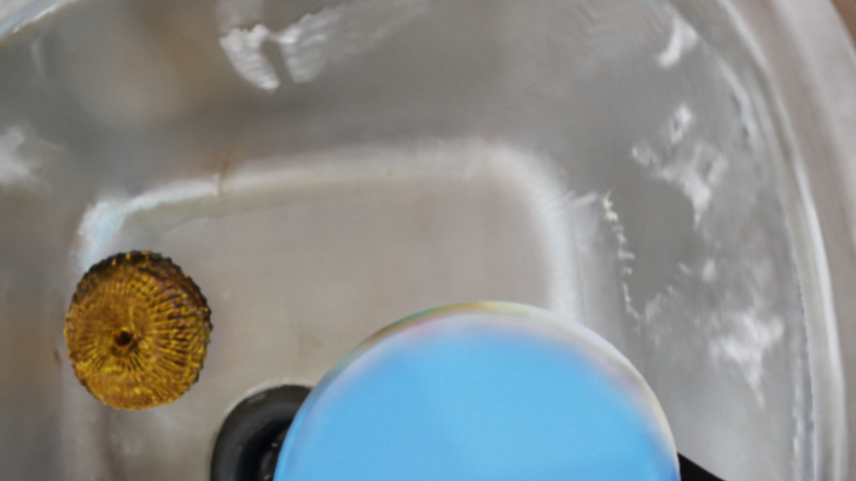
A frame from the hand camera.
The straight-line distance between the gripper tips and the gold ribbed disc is 0.195 meters.
